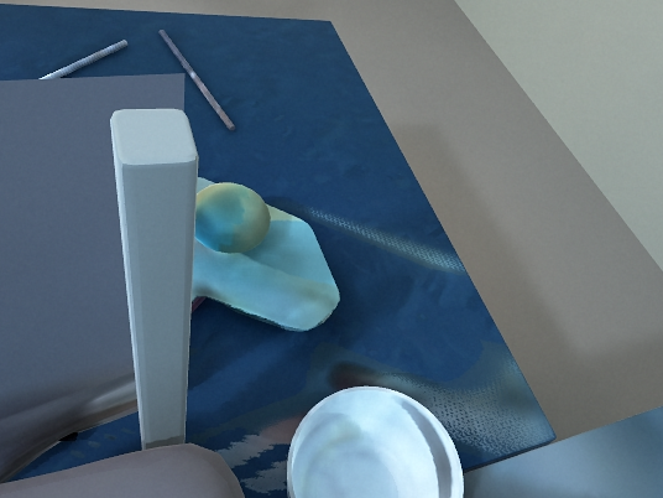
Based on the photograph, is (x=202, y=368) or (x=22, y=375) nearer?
(x=22, y=375)

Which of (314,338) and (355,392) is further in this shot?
(314,338)

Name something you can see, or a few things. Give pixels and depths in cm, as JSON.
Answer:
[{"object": "thin rod", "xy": [199, 86], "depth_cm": 70.7}, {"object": "white bowl", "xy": [354, 494], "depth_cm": 44.2}]

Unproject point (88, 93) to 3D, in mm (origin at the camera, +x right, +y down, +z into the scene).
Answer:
(-78, -50, 195)

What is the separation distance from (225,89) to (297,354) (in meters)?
0.370

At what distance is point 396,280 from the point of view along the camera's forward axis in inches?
23.13

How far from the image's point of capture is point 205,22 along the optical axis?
0.803 meters

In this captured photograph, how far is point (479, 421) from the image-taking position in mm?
505

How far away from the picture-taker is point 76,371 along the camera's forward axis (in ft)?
1.085

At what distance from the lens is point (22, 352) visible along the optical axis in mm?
293

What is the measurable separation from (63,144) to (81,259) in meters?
0.066

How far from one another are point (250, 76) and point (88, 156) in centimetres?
56.7

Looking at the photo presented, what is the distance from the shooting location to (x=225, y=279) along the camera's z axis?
1.664 feet

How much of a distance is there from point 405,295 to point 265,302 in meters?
0.152

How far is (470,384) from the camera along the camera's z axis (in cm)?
52.7

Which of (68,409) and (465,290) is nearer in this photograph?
(68,409)

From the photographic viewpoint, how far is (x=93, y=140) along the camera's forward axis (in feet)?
0.690

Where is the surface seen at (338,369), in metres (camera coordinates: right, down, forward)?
(0.007, 0.106, 0.510)
